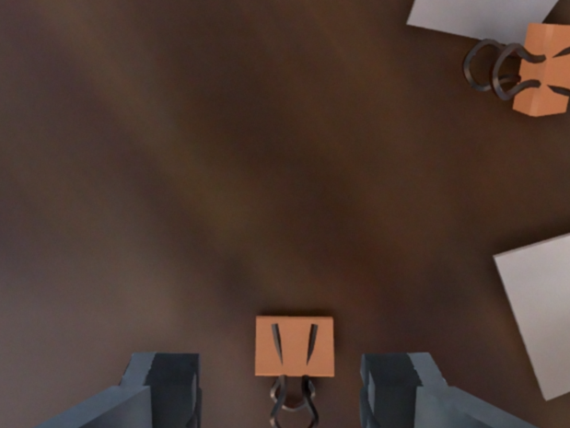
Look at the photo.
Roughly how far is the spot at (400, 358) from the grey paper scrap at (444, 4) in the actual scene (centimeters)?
7.8
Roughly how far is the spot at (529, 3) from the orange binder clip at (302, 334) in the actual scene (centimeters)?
9.2
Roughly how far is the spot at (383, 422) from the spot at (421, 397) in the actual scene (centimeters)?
1.0
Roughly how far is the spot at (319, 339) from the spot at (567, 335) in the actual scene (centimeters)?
6.2
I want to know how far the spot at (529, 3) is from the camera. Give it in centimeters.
13.8
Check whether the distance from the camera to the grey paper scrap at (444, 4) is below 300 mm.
yes
